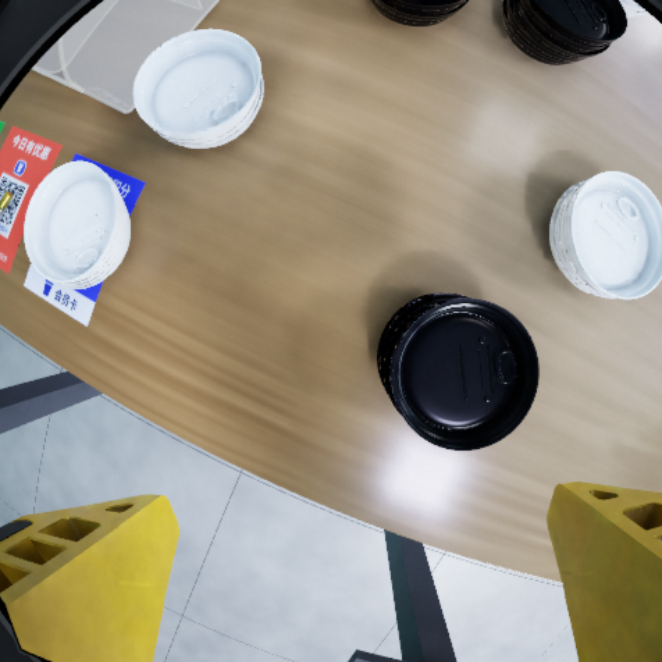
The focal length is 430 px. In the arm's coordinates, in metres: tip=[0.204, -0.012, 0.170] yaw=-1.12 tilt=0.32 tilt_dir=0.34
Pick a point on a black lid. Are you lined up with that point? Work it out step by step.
Black lid: at (481, 345)
Spot straight below the gripper: (352, 376)
Gap right in the picture ≈ 0.074 m
Gap up in the picture ≈ 0.023 m
Picture right, in the arm's axes = (cos(yaw), sin(yaw)) = (cos(-1.12), sin(-1.12)) = (0.436, -0.900)
Picture up, in the arm's axes = (-sin(yaw), cos(yaw)) = (0.900, 0.436)
Move = gap right × picture right + gap up × picture up = 0.074 × (0.436, -0.900) + 0.023 × (0.900, 0.436) = (0.053, -0.057) m
Goal = tip + move = (0.204, -0.012) + (0.053, -0.057) = (0.257, -0.069) m
Distance to move = √(0.053² + (-0.057)²) = 0.078 m
Lined up (within 0.02 m)? 0.078 ≥ 0.02, so no
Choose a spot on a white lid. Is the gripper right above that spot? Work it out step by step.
White lid: at (70, 234)
Spot straight below the gripper: (352, 376)
Gap right in the picture ≈ -0.195 m
Gap up in the picture ≈ 0.110 m
Picture right, in the arm's axes = (cos(yaw), sin(yaw)) = (cos(-1.12), sin(-1.12)) = (0.436, -0.900)
Picture up, in the arm's axes = (-sin(yaw), cos(yaw)) = (0.900, 0.436)
Move = gap right × picture right + gap up × picture up = -0.195 × (0.436, -0.900) + 0.110 × (0.900, 0.436) = (0.014, 0.223) m
Goal = tip + move = (0.204, -0.012) + (0.014, 0.223) = (0.218, 0.211) m
Distance to move = √(0.014² + 0.223²) = 0.223 m
Lined up (within 0.02 m)? 0.223 ≥ 0.02, so no
